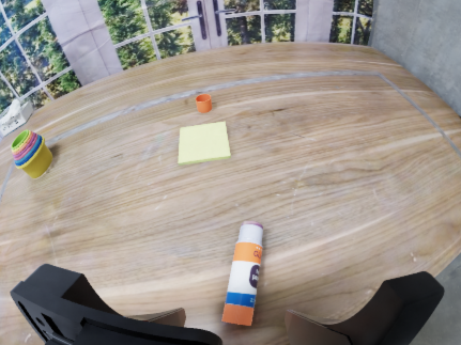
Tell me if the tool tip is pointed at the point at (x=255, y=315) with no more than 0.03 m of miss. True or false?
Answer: False
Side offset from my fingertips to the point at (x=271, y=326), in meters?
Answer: 0.034 m right
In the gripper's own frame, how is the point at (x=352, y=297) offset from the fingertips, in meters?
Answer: 0.123 m right, 0.040 m down and 0.042 m forward
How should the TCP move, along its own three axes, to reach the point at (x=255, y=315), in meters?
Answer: 0.018 m right, 0.048 m down and 0.037 m forward
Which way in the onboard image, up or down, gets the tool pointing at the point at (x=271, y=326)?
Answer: Down
